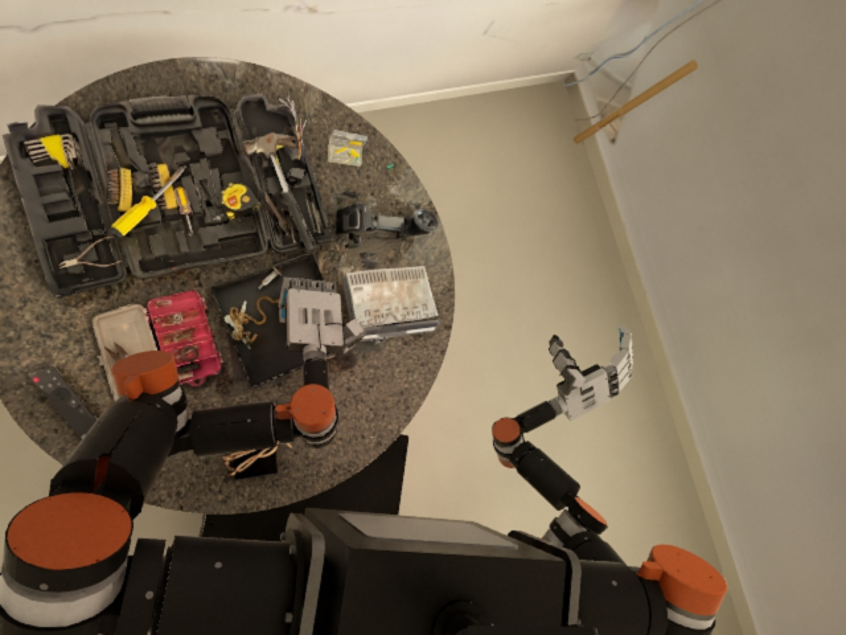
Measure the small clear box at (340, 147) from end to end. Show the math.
Physical size ≈ 8.0 cm
Opposite edges: (327, 145), (362, 151)
Size in pixels = √((362 − 327)² + (151 − 145)²) = 36 px
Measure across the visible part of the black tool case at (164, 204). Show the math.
Physical size ≈ 35.3 cm
Opposite edges: (142, 97), (178, 272)
Size in pixels = √((178 − 142)² + (272 − 97)²) = 179 px
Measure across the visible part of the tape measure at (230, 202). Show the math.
Physical size ≈ 8.1 cm
Opposite edges: (216, 208), (252, 193)
Size in pixels = √((252 − 216)² + (208 − 193)²) = 39 px
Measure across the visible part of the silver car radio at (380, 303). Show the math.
Physical size ≈ 19.4 cm
Opposite edges: (347, 311), (432, 293)
Size in pixels = √((432 − 347)² + (311 − 293)²) = 87 px
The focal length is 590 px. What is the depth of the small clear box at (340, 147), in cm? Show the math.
Distance = focal length × physical size ÷ size in pixels = 590 × 8.0 ÷ 36 = 131.1 cm
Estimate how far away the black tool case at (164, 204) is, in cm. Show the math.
Distance = focal length × physical size ÷ size in pixels = 590 × 35.3 ÷ 179 = 116.4 cm
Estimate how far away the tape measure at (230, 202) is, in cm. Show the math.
Distance = focal length × physical size ÷ size in pixels = 590 × 8.1 ÷ 39 = 122.5 cm
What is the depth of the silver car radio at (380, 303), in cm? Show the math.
Distance = focal length × physical size ÷ size in pixels = 590 × 19.4 ÷ 87 = 131.6 cm
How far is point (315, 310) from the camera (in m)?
1.123
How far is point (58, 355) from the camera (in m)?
1.101
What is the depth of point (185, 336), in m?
1.155
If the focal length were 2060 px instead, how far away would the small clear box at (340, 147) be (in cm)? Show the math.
Distance = focal length × physical size ÷ size in pixels = 2060 × 8.0 ÷ 36 = 457.8 cm
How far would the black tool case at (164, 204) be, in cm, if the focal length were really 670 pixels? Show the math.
Distance = focal length × physical size ÷ size in pixels = 670 × 35.3 ÷ 179 = 132.1 cm
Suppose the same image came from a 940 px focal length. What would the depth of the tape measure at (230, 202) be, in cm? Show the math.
Distance = focal length × physical size ÷ size in pixels = 940 × 8.1 ÷ 39 = 195.2 cm
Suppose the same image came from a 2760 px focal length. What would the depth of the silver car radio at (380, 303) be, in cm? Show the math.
Distance = focal length × physical size ÷ size in pixels = 2760 × 19.4 ÷ 87 = 615.4 cm
